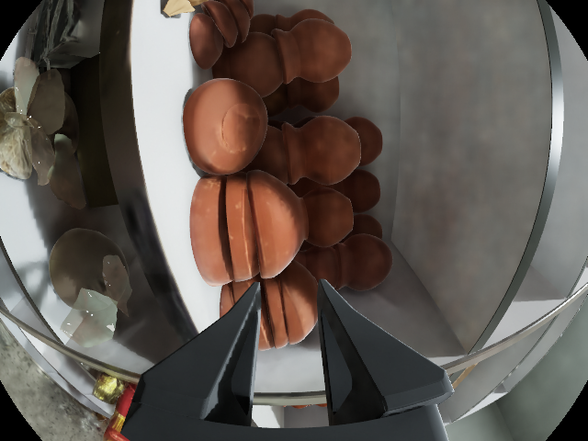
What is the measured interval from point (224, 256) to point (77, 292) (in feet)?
0.888

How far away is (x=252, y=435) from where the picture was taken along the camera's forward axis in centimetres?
3.0

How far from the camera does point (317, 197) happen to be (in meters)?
0.294

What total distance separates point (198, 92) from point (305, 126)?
146 millimetres

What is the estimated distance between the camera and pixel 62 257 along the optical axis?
21.3 cm

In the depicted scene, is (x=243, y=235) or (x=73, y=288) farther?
(x=73, y=288)

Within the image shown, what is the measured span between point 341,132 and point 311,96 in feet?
0.351

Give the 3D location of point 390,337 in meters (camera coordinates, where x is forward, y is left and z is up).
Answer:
(0.056, -0.027, -0.033)

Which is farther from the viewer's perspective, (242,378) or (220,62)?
(220,62)

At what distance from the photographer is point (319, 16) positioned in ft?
0.784

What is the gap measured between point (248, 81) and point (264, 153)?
8.4cm

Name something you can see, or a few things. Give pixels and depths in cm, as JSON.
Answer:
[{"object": "grey-brown oval disc", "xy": [87, 273], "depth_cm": 22.7}]

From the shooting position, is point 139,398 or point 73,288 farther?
point 73,288

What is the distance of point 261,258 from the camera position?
17.9cm

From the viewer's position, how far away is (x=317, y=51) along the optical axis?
200 mm

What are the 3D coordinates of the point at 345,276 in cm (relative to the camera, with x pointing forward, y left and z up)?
(32.2, -7.5, -8.1)

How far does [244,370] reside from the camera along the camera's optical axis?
83 millimetres

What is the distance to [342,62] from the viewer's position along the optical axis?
218 millimetres
